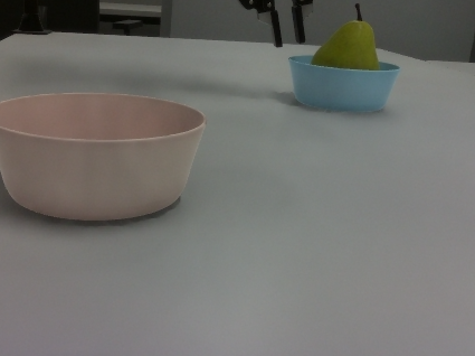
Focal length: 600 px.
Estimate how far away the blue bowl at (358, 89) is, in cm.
61.8
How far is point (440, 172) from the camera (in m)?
0.42
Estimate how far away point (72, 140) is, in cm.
27.2
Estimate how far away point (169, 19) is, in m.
1.79
